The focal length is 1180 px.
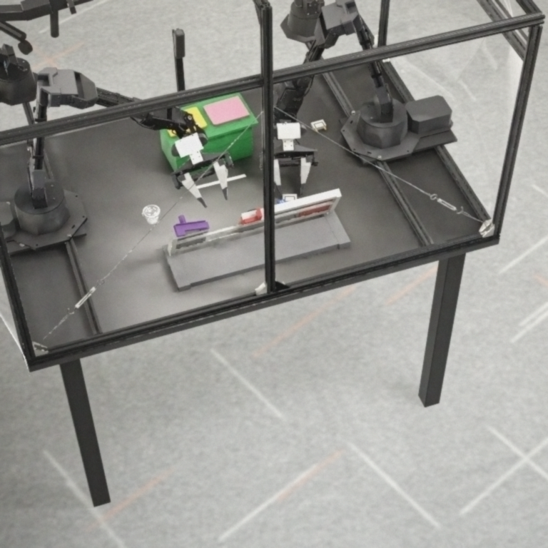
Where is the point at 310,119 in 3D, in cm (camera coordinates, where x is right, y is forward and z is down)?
(10.1, 325.0, -42.6)

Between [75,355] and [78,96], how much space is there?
0.597m

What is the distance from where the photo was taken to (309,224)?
116.77 inches

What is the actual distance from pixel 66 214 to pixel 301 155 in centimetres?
62.8

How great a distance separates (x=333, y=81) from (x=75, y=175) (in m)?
0.777

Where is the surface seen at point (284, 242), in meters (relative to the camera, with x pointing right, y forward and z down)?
(0.026, 2.927, -0.079)

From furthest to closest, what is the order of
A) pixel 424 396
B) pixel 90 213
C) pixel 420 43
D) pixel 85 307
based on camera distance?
pixel 424 396 → pixel 90 213 → pixel 85 307 → pixel 420 43

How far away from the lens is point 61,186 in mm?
2942

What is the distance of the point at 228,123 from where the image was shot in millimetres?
3058

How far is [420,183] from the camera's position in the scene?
308.7 centimetres

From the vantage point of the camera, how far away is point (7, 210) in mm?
2928

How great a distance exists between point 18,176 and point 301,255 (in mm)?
798

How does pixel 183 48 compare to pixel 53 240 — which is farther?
pixel 183 48

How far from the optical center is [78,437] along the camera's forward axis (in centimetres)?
303.3

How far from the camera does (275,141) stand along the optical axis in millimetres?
3193

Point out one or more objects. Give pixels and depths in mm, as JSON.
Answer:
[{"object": "blank panel", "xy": [231, 105], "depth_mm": 3093}]

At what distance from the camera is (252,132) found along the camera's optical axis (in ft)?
10.556

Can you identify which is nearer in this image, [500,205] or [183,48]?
[500,205]
